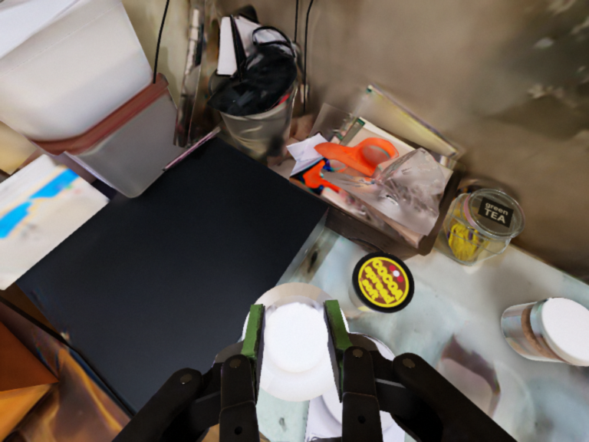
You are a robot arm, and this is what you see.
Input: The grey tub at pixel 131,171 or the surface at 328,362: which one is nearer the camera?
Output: surface at 328,362
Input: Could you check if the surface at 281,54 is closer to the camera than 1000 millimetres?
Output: yes
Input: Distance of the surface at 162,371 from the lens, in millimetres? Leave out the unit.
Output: 346
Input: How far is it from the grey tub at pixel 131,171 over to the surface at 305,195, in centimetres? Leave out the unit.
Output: 30.0
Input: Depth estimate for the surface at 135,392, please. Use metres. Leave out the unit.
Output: 0.336
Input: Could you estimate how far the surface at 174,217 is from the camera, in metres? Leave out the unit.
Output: 0.448
